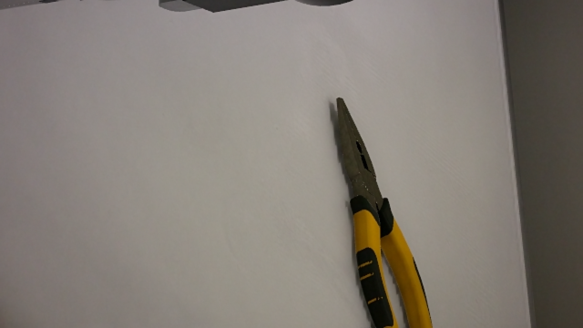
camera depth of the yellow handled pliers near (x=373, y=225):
4.8 feet
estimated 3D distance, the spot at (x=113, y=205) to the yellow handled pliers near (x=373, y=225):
0.8 feet
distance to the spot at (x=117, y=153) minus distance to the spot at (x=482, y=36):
-1.6 feet
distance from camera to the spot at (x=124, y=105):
4.2 feet
